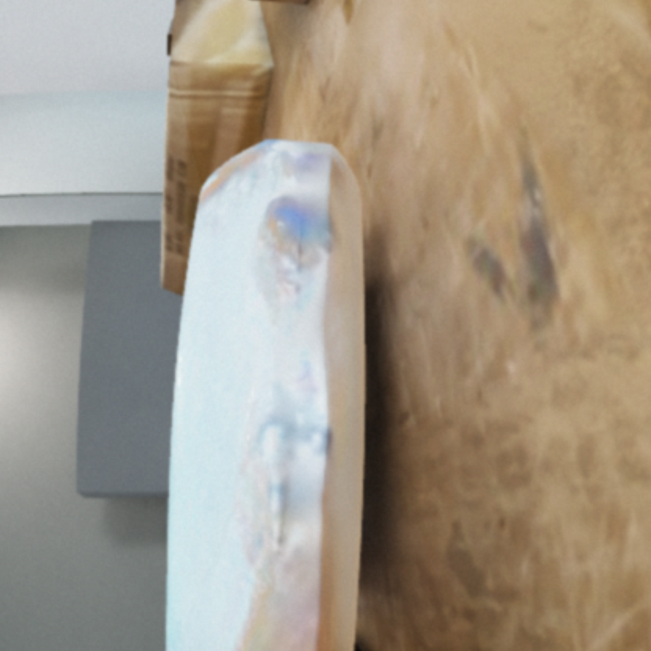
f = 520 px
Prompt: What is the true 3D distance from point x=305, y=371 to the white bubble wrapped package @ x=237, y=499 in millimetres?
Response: 44 mm

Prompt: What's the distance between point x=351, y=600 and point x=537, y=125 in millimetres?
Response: 172 mm

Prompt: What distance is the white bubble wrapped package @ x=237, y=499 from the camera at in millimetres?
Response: 147 mm

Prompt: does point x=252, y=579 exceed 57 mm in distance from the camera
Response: yes

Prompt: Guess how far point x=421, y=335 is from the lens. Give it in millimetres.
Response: 238 mm

